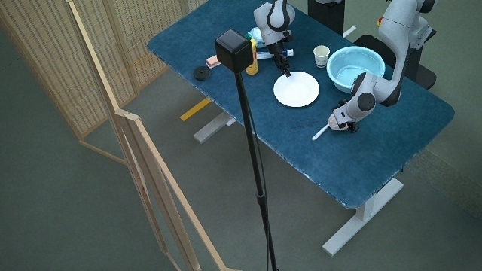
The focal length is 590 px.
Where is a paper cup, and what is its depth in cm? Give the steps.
Pixel: (319, 52)
Opposite edges: (321, 46), (321, 67)
Size in pixels = 67 - 46 = 21 px
True size: about 10.1 cm
Distance = focal length * true size / size in pixels = 590 * 10.1 / 21 = 283.8 cm
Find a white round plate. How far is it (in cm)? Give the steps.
Pixel: (294, 93)
Opposite edges: (273, 89), (319, 89)
Size in pixels = 319 - 273 = 46 px
True size: about 20.9 cm
Distance = focal length * true size / size in pixels = 590 * 20.9 / 46 = 268.1 cm
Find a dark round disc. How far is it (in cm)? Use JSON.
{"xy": [198, 74], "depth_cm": 284.0}
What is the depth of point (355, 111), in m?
2.252
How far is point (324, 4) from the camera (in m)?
3.070
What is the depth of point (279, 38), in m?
2.676
